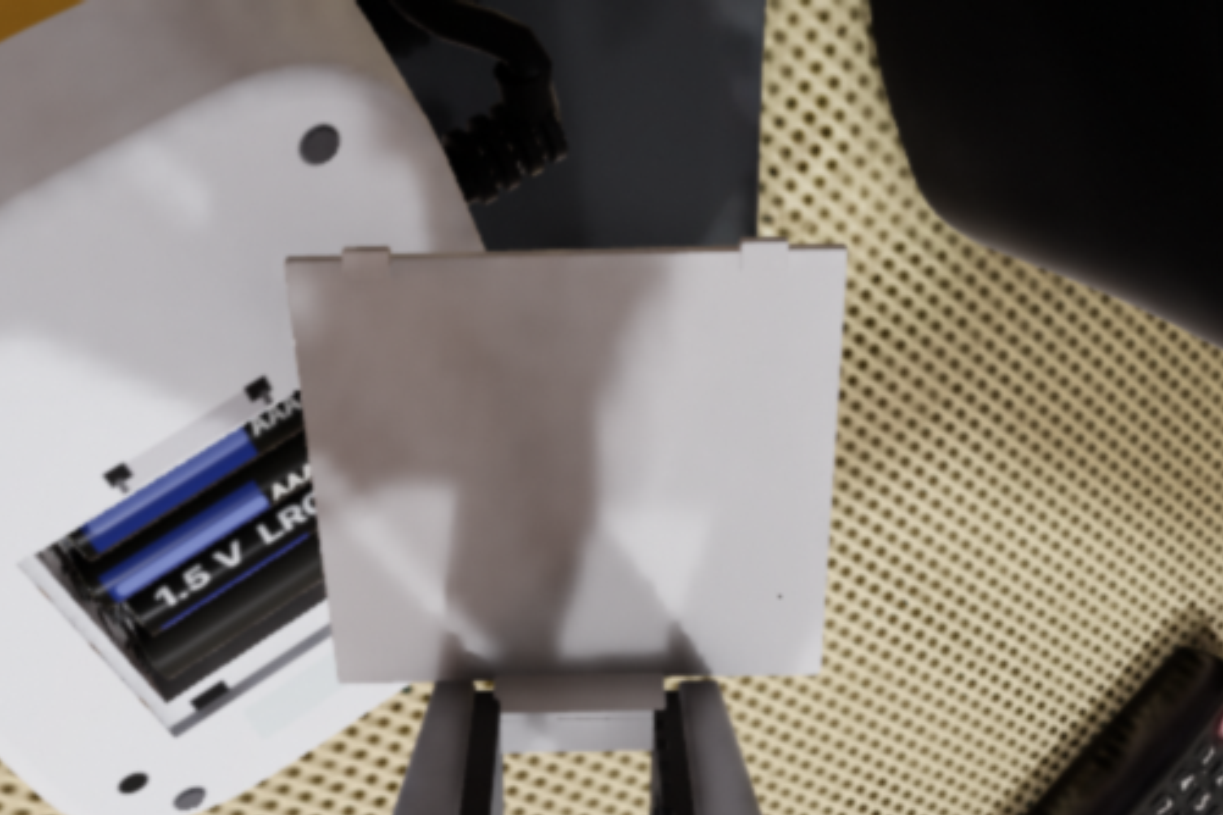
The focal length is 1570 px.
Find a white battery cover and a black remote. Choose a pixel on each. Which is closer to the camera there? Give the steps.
White battery cover: pixel (450, 445), depth ≈ 16.1 cm
Black remote: pixel (1126, 796), depth ≈ 39.3 cm
Comparison: 16.1 < 39.3
Closer to the camera: white battery cover
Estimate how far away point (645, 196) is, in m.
0.274
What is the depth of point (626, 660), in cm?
17.5
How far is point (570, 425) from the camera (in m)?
0.160
